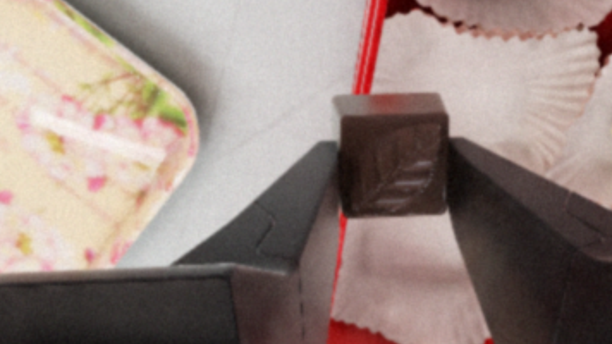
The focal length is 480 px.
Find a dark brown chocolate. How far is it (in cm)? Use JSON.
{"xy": [375, 174], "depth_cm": 9.8}
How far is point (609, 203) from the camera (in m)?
0.186
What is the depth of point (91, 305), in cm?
3.3
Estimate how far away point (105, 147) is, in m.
0.199
